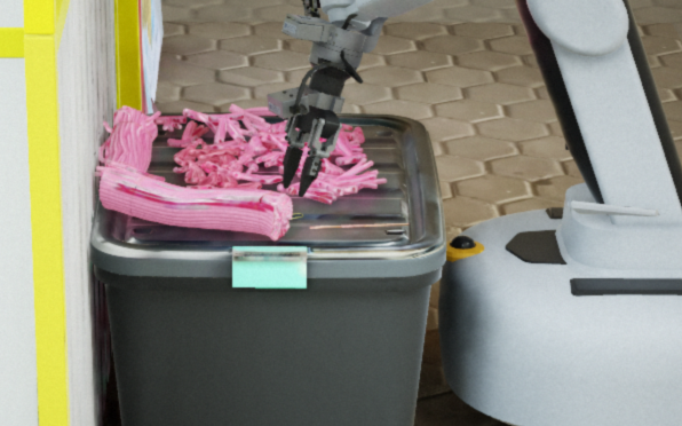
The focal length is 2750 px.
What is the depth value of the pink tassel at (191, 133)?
As far as I can tell, the pink tassel at (191, 133) is 4.35 metres from the camera.
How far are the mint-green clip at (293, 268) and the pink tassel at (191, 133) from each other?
A straight line from the mint-green clip at (293, 268) to the pink tassel at (191, 133) would be 0.58 metres long.
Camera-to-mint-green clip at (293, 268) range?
The camera is separated from the mint-green clip at (293, 268) by 3.84 metres.
